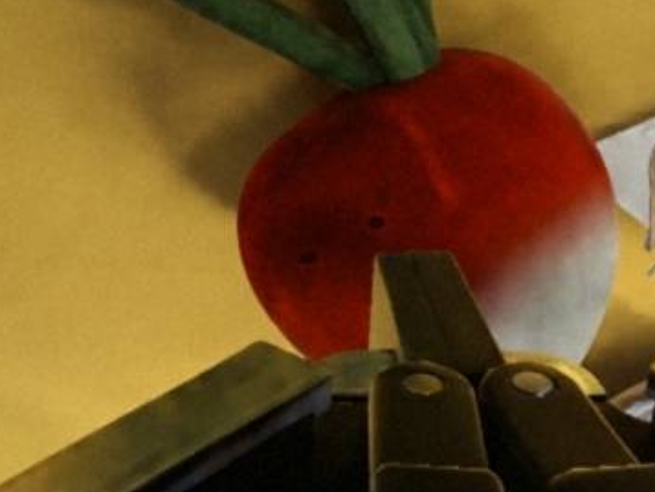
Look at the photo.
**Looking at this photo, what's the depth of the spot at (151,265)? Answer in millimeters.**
300mm

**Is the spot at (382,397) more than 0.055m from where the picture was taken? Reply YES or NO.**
YES

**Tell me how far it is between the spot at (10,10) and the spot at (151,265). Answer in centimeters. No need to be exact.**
8cm

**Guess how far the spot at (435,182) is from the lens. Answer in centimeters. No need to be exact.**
20cm

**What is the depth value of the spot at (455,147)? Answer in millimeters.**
201mm

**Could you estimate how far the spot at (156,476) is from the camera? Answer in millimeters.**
102mm

